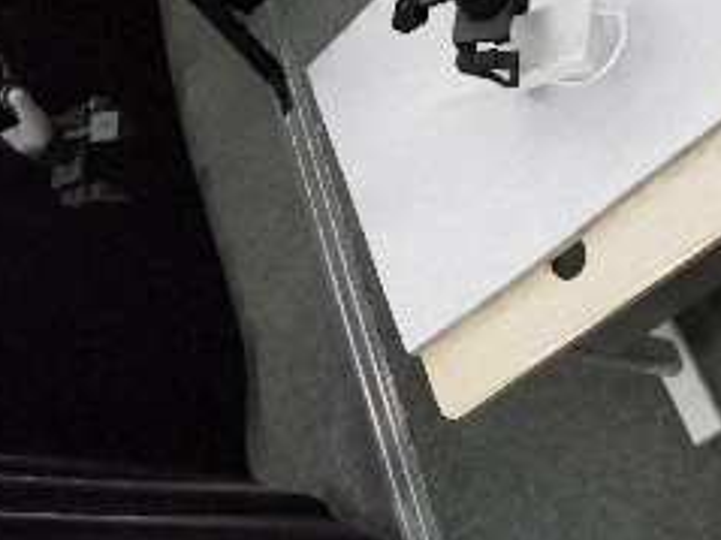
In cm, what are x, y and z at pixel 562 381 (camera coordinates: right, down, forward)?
(35.5, 19.5, 214.1)

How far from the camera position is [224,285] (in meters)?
2.769

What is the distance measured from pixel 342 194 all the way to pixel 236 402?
50.6 centimetres

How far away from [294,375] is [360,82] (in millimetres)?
1087

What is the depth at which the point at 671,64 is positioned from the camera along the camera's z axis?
4.345 feet

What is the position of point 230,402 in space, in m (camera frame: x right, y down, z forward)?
(-0.280, 0.285, 2.635)

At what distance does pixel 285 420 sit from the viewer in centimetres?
263.9

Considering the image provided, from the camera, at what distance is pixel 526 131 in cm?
145.6

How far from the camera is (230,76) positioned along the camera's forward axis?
299.2cm

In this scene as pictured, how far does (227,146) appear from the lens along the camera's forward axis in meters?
2.953

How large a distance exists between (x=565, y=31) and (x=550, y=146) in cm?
17.7

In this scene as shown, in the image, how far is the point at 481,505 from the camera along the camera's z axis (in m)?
2.226

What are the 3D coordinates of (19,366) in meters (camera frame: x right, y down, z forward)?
(-0.643, 0.181, 2.299)

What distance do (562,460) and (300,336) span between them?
0.742m

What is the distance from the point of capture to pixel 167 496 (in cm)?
221.4

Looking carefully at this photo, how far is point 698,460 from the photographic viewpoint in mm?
1934
